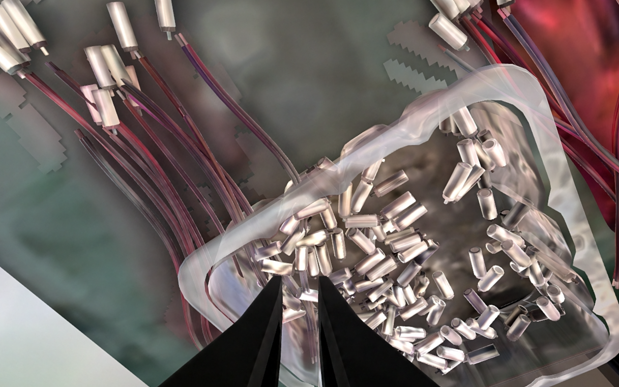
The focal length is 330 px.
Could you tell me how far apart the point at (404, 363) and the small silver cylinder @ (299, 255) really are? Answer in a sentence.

Going straight from the point at (404, 363) to the small silver cylinder @ (299, 255) covers 7.4 cm.

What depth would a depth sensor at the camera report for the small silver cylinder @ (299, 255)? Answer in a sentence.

The camera's distance to the small silver cylinder @ (299, 255) comes out to 13.1 cm.

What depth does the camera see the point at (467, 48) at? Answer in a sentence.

The photo places the point at (467, 48) at a depth of 11.1 cm.

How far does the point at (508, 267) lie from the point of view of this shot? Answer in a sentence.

Looking through the camera, the point at (508, 267) is about 15.5 cm away.

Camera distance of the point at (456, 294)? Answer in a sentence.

From the lens, the point at (456, 294) is about 16.0 cm away.

